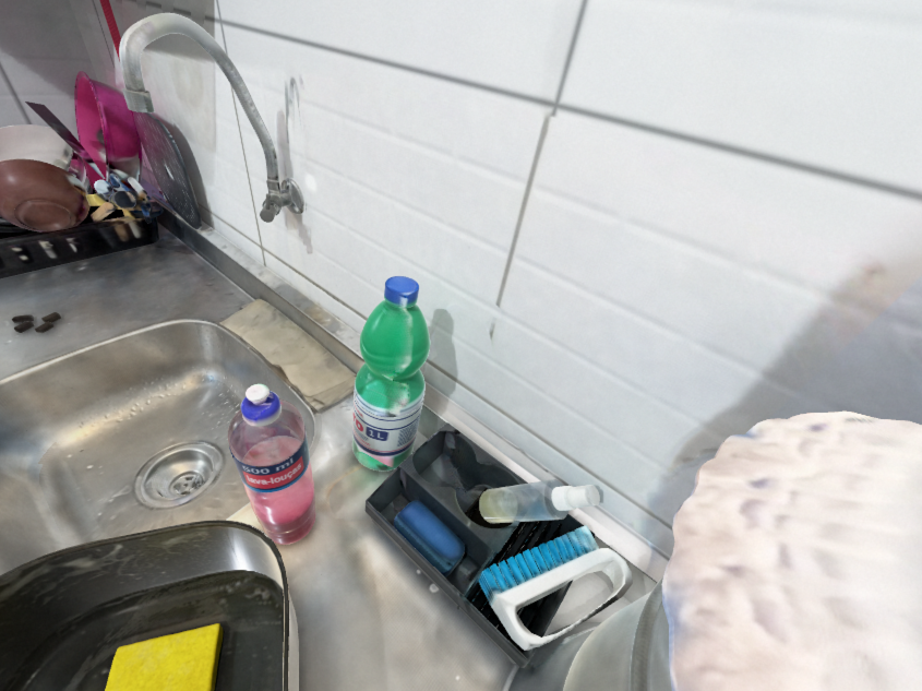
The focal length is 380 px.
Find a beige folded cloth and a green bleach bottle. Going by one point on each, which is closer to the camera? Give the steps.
Beige folded cloth: at (327, 382), depth ~ 62.4 cm
Green bleach bottle: at (379, 410), depth ~ 43.8 cm
Comparison: 43.8 < 62.4
Answer: green bleach bottle
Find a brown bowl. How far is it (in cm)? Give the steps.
Position in the image: (52, 209)
Edge pixels: (33, 159), (33, 230)
Size in the image = 230 - 159 = 71 px
Physical size ~ 12.6 cm
Distance from the camera = focal length * physical size / size in the image = 380 * 12.6 / 71 = 67.4 cm
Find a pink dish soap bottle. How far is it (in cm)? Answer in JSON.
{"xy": [286, 493], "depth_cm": 36.1}
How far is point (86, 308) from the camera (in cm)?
69.1
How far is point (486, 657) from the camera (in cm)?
38.1
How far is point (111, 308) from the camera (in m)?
0.700
